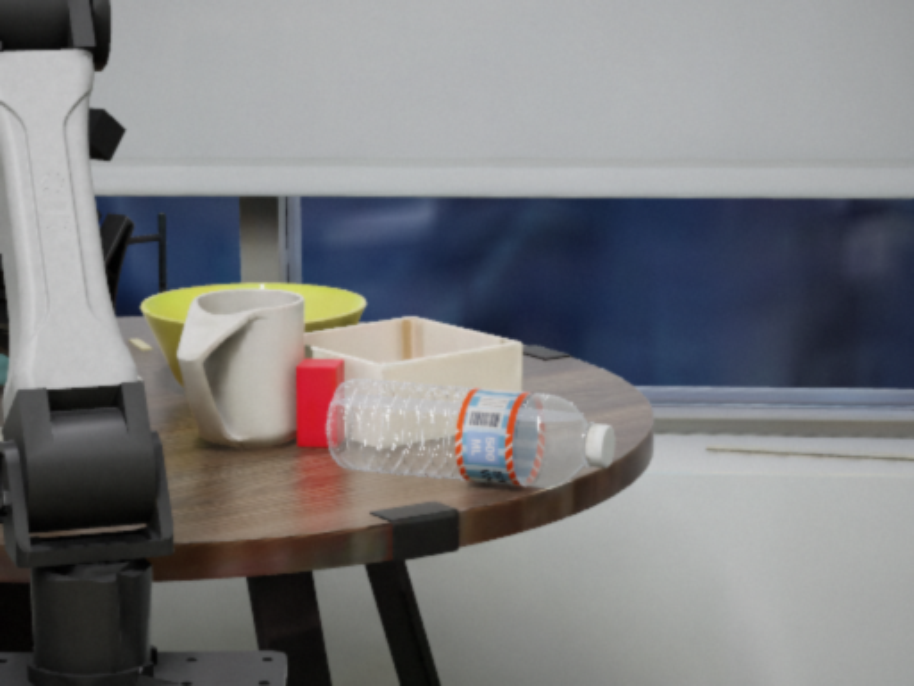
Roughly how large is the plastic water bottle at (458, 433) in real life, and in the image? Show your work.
True size ~ 18.1 cm
Opposite edges: (326, 422), (585, 444)
Size in the image = sqrt((585 - 326)**2 + (444 - 422)**2) = 260 px
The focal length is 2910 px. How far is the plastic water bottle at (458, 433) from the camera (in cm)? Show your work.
Distance = focal length * true size / size in the image = 2910 * 18.1 / 260 = 202.6 cm
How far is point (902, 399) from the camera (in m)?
3.026
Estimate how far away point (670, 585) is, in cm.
283.3
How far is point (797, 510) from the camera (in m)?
2.806
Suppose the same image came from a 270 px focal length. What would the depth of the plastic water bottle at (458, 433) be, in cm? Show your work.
Distance = focal length * true size / size in the image = 270 * 18.1 / 260 = 18.8 cm
